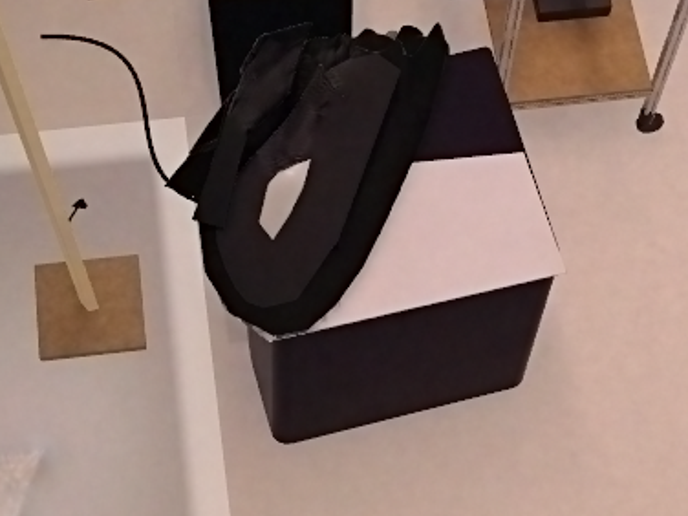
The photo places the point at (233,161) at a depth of 2.34 meters.
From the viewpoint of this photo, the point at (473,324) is 2.43 meters away.
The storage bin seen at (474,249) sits 2.33 meters from the camera.
